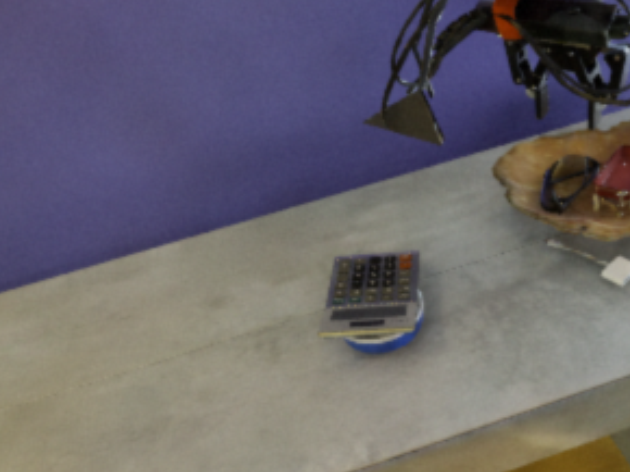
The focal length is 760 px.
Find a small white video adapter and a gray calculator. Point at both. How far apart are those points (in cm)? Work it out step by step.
Small white video adapter: pixel (628, 270), depth ≈ 84.7 cm
Gray calculator: pixel (385, 281), depth ≈ 83.9 cm
Gap across the image ≈ 27.2 cm
Depth gap = 84.7 - 83.9 = 0.8 cm
Distance = √(gap across the image² + depth gap²) = √(27.2² + 0.8²) = 27.2 cm
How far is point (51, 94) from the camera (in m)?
0.914
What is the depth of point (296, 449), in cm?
73.4
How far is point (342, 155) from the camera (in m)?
1.081
